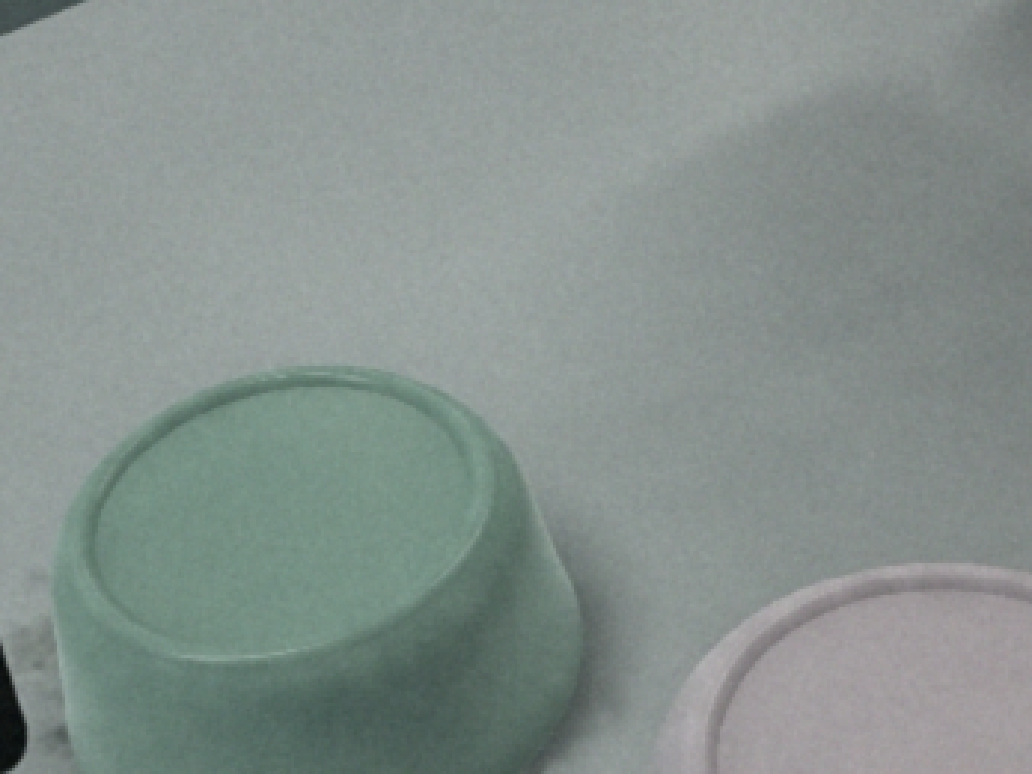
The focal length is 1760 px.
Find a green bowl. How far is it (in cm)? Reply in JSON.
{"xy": [301, 593], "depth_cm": 34.1}
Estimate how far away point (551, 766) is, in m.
0.36
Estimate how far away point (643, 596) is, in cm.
39.1
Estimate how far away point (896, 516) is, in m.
0.40
